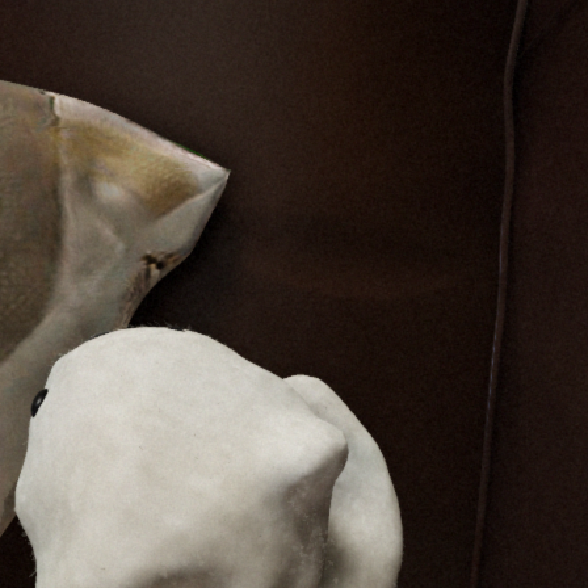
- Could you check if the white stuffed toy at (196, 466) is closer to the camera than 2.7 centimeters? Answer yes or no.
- no
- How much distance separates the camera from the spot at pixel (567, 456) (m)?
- 0.150 meters
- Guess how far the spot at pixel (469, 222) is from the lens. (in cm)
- 20.1 centimeters
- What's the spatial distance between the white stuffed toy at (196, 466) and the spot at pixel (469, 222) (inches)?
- 6.8 inches
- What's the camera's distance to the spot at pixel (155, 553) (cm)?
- 5.7 centimeters
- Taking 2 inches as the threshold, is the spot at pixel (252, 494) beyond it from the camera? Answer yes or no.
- yes
